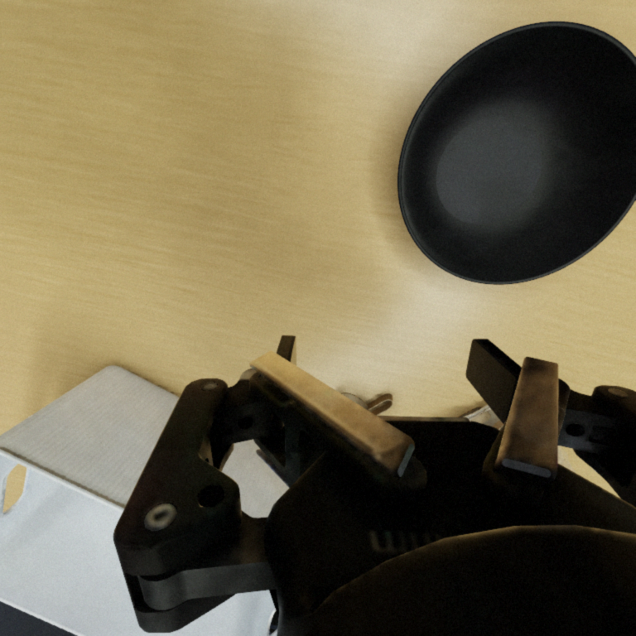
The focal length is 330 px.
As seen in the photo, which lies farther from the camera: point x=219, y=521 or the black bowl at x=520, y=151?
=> the black bowl at x=520, y=151
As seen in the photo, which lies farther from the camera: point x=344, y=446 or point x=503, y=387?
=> point x=503, y=387
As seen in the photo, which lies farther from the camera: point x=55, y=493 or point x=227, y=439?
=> point x=55, y=493
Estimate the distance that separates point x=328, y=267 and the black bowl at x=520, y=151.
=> 20.0 centimeters
